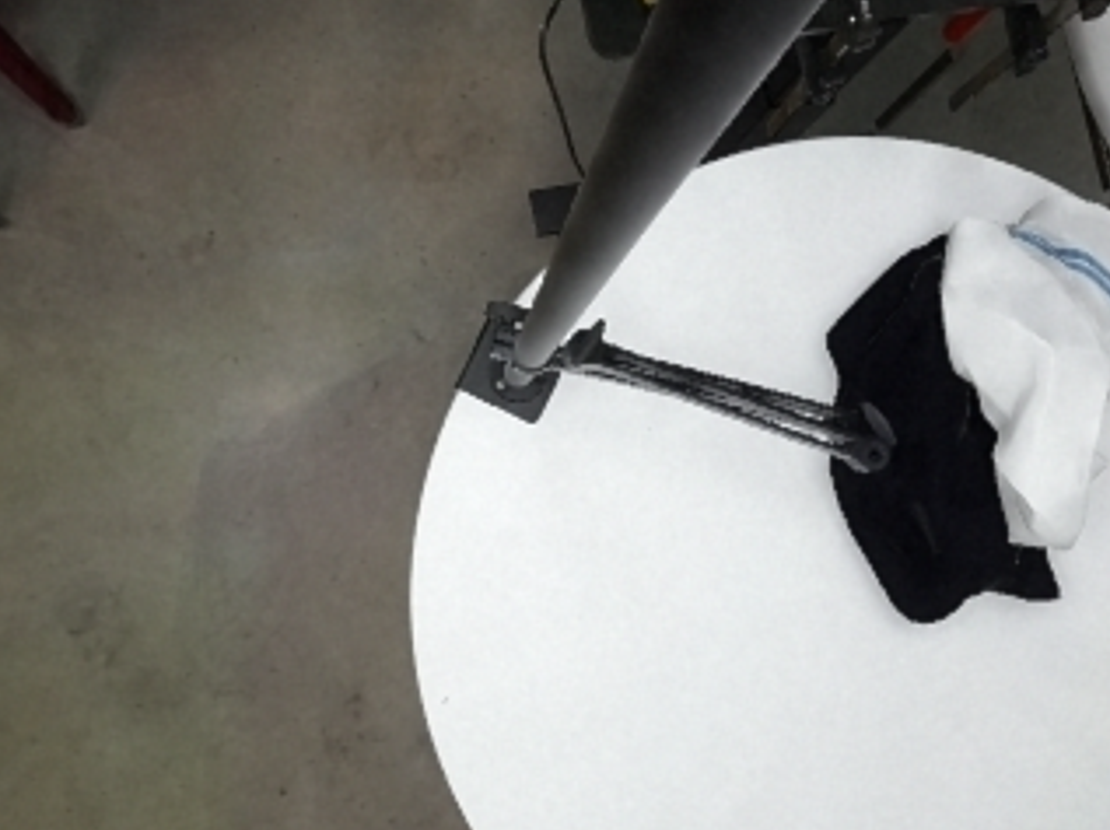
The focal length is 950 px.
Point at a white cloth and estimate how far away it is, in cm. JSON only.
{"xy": [1027, 365], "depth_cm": 81.0}
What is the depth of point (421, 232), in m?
1.604
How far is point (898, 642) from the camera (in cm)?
92.9
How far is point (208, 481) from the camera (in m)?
1.571
